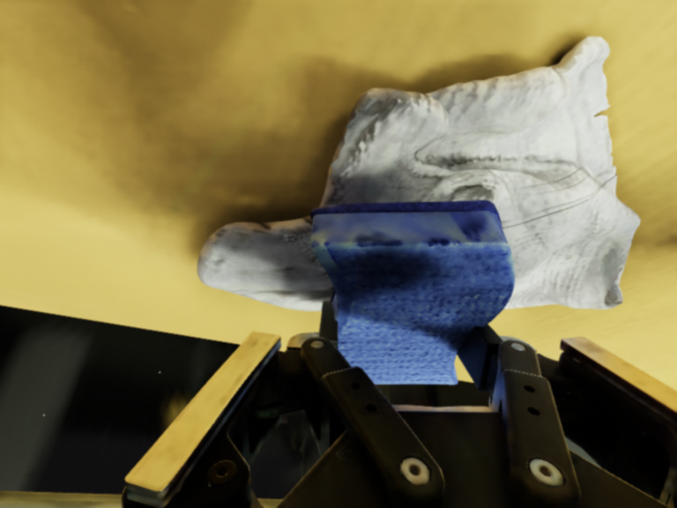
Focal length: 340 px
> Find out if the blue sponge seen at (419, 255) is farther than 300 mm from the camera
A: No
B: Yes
A
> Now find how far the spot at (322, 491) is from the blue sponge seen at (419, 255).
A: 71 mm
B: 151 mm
A
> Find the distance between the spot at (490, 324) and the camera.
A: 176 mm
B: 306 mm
B
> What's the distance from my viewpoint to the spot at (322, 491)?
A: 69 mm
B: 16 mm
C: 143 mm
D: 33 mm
A
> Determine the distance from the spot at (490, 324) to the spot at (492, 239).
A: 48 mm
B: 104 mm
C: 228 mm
C
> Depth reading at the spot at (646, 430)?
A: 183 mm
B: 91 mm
B
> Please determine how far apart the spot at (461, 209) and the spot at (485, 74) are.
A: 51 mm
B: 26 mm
A
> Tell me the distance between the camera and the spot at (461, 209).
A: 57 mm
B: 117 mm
B
